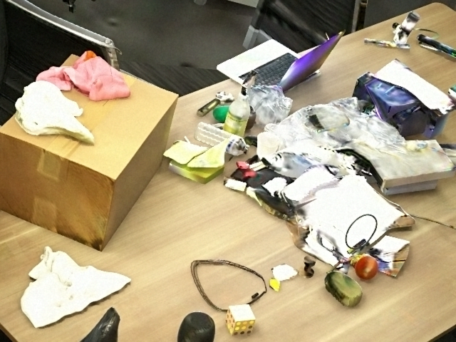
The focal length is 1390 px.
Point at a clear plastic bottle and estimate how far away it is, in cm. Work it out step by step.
Location: (216, 137)
Endpoints: (195, 129), (244, 148)
Apparent span = √((244 - 195)² + (148 - 129)²) = 53 px
Actual span ≈ 16.4 cm
Distance from the camera = focal length × actual span / apparent span = 1390 × 16.4 / 53 = 430.1 cm
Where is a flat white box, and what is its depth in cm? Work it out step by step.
Location: (395, 171)
Endpoints: (369, 172), (451, 161)
Apparent span = √((451 - 369)² + (172 - 161)²) = 83 px
Actual span ≈ 27.0 cm
Distance from the camera = focal length × actual span / apparent span = 1390 × 27.0 / 83 = 452.2 cm
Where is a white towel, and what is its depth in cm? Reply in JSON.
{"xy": [50, 294], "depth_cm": 363.2}
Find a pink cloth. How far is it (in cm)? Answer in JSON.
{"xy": [97, 73], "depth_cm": 395.1}
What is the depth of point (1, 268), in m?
3.72
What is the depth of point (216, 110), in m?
4.43
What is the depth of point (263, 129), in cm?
445.5
